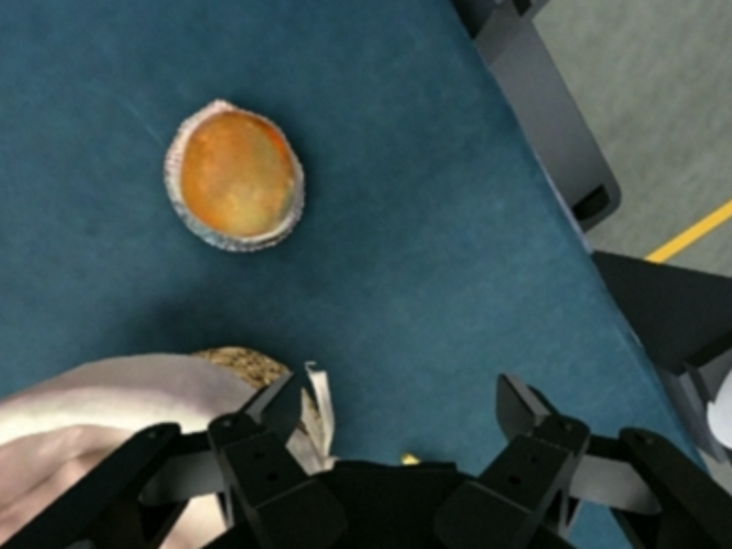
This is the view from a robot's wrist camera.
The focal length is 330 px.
| depth offset point (566, 366) relative to point (297, 499) (cm) | 22.6 |
| point (229, 436) z distance from camera (cm) | 9.1 |
| point (291, 310) vs point (287, 532) nearer | point (287, 532) |
